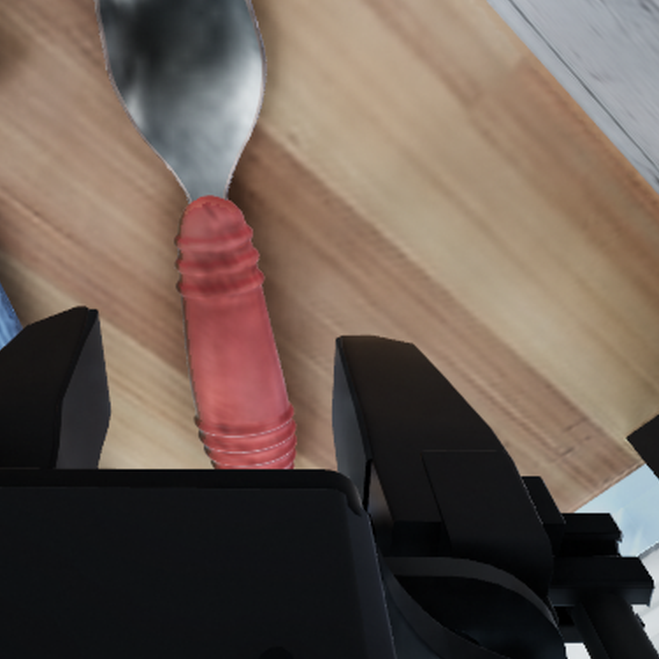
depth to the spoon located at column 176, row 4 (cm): 11.6
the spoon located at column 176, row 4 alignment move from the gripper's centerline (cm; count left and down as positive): +0.8, -6.1
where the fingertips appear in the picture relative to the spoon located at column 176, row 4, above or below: below
